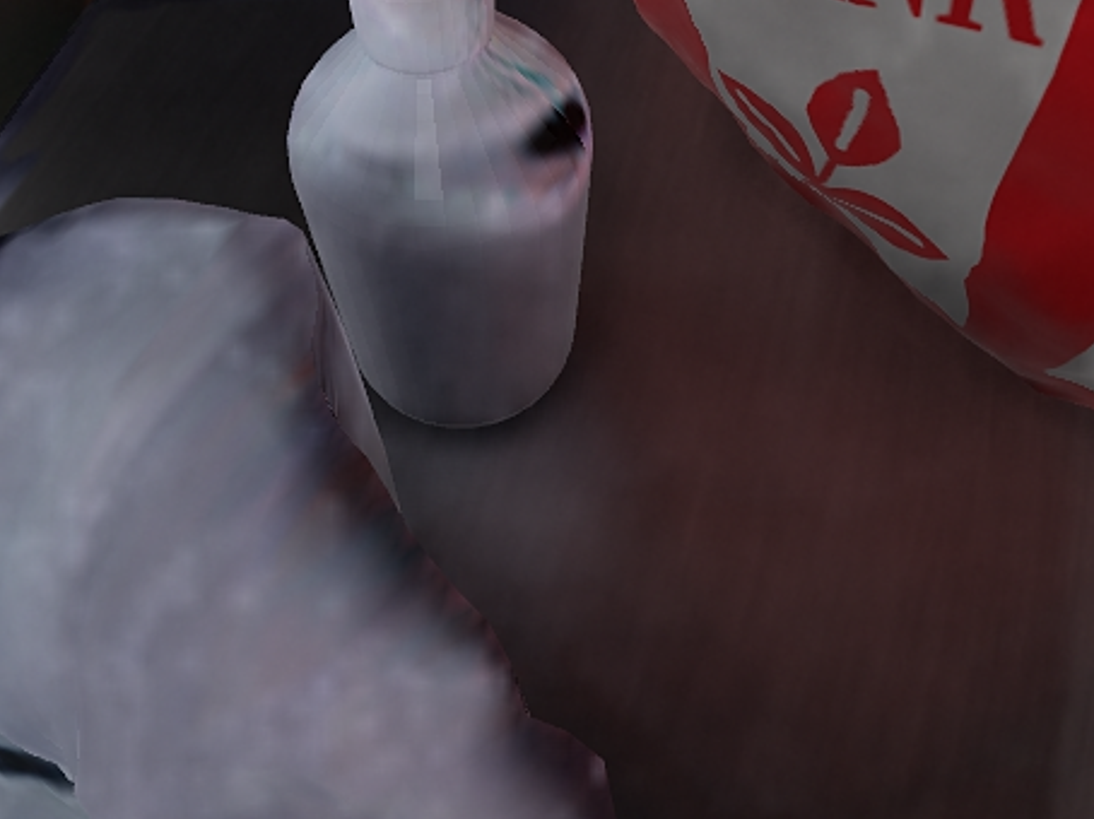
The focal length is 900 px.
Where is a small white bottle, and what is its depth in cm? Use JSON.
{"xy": [485, 201], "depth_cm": 12.2}
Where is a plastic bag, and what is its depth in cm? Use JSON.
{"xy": [143, 639], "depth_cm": 6.9}
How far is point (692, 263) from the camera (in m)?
0.203
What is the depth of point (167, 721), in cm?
6.5
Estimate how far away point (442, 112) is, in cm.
11.8
